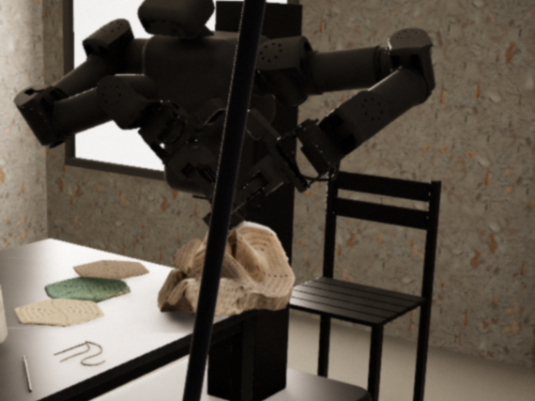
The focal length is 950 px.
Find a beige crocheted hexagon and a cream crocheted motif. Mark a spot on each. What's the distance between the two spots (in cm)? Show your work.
Beige crocheted hexagon: pixel (110, 271), depth ≈ 205.1 cm
Cream crocheted motif: pixel (64, 307), depth ≈ 179.2 cm
Offset across the image ≈ 7.4 cm
Depth offset = 205.1 - 179.2 = 25.9 cm
Total distance = sqrt(offset across the image^2 + depth offset^2) = sqrt(7.4^2 + 25.9^2) = 26.9 cm
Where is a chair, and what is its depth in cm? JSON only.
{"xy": [368, 310], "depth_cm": 288.7}
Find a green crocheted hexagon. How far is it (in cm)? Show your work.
Position in the image: (91, 285)
Edge pixels: (45, 289), (129, 289)
Span in the image = 129 - 45 = 84 px
Actual span ≈ 16.6 cm
Distance from the camera = focal length * actual span / span in the image = 950 * 16.6 / 84 = 187.7 cm
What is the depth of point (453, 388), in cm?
350.7
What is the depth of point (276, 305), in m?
1.767
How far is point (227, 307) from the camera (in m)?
1.696
